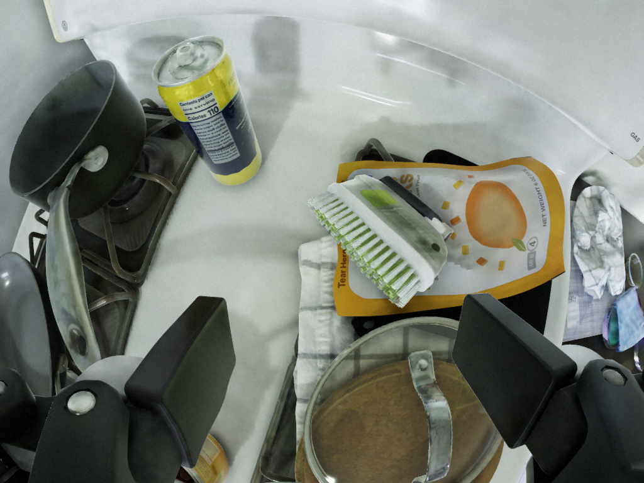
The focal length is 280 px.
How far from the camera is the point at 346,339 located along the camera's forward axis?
20.1cm

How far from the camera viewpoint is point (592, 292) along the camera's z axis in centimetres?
40.0

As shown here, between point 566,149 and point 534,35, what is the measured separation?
0.182 m

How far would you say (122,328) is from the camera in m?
0.228

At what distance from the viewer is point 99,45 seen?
0.859ft

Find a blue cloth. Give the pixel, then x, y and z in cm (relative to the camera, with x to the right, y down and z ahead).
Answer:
(631, 300), at (76.6, 14.6, 37.5)

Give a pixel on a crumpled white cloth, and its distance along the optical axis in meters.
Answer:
[597, 238], 0.398 meters

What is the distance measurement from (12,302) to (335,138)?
0.468 m

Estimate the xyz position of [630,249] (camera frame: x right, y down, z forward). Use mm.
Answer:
(857, 24, 435)

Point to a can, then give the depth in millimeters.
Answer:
[197, 69], 143 millimeters

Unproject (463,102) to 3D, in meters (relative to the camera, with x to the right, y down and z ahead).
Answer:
(0.154, -0.151, 0.252)

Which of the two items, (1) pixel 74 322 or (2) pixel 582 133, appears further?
(2) pixel 582 133

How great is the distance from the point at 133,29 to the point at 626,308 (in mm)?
1103

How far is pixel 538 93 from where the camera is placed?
6.39 inches

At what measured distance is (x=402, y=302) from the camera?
0.559ft

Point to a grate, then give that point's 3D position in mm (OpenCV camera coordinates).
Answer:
(129, 277), at (-192, 35, 232)

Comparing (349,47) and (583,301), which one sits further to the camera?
(583,301)

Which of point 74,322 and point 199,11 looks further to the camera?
point 199,11

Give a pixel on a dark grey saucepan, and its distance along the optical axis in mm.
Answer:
[88,146], 167 mm

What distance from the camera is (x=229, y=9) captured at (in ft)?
0.583

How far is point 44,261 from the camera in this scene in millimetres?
258

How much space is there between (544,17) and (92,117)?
48.5cm
